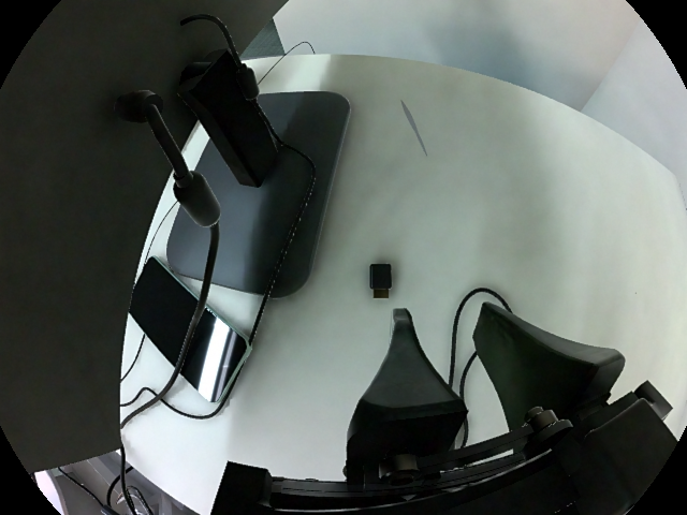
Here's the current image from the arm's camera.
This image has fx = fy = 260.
Operator: Work out how far the small black adapter seen at (383, 270) is from the camera's viewpoint. I need it in cm. A rough figure will do. Format: JSON
Robot: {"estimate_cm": 20}
Operator: Work out how far the coiled black cable seen at (503, 303) is from the camera's viewpoint. I need it in cm. A rough figure will do. Format: JSON
Robot: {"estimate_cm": 18}
Operator: Work out how far the point at (579, 155) is from the camera's viewpoint. I need it in cm. A rough figure will do. Format: JSON
Robot: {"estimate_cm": 21}
Operator: Work out how far the point at (380, 296) is from the camera's viewpoint. I need it in cm. A rough figure will do. Format: JSON
Robot: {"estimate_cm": 19}
Operator: Work out how far the point at (410, 357) is from the camera's viewpoint. I need it in cm. A rough figure will do. Format: JSON
Robot: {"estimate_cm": 7}
Operator: Work out how far the point at (256, 254) is from the camera's viewpoint. I need it in cm. A rough figure will do. Format: JSON
Robot: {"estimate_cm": 21}
Operator: Estimate the extra distance from the camera to the point at (434, 91) compared with the point at (371, 279). I need it in cm. A rough figure will do. Format: JSON
Robot: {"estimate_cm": 6}
Operator: How far back from the lens is the point at (107, 268)? I need it in cm. A rough figure will do. Format: JSON
Robot: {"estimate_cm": 10}
